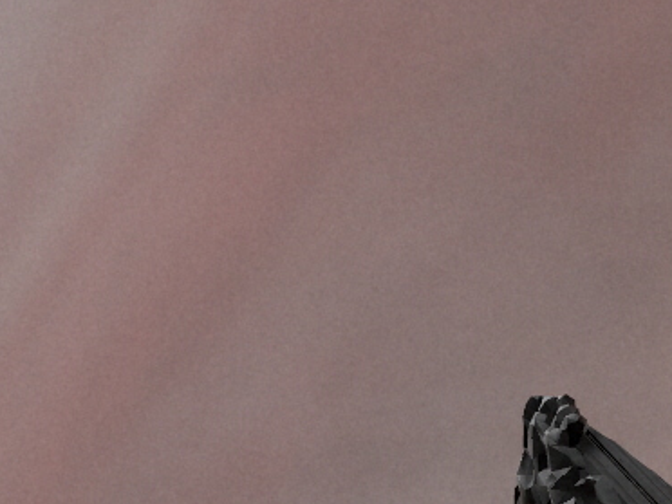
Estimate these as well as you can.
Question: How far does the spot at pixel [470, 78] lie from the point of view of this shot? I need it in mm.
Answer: It's about 181 millimetres away.

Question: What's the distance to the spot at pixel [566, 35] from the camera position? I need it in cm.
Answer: Roughly 17.5 centimetres from the viewpoint.

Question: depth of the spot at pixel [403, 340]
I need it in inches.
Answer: It's about 7.8 inches away.

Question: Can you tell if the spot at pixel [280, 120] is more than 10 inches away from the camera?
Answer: no

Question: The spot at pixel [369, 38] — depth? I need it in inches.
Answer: Close to 7.2 inches.

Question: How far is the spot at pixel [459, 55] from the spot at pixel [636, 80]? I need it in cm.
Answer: 2.7 centimetres

